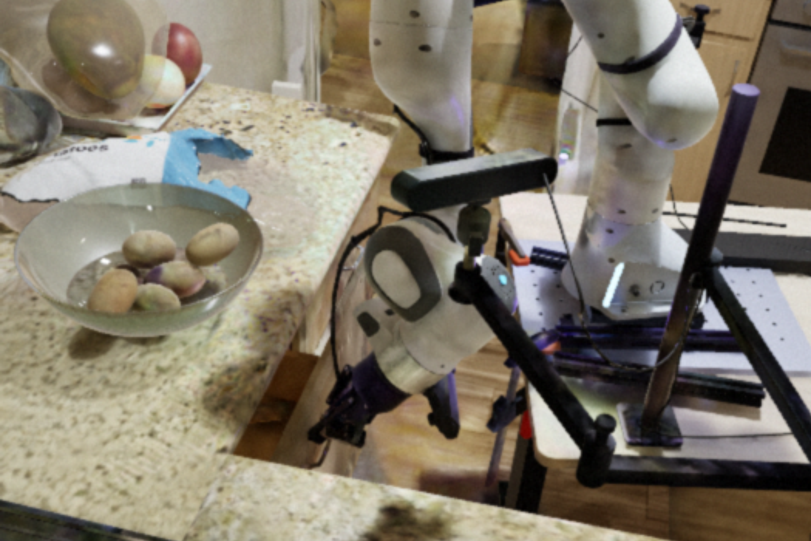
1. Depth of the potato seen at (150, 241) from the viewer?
About 46.9 in from the camera.
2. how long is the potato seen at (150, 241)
Maybe 2.9 in.
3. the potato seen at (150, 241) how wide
Around 1.9 in, I'd say.
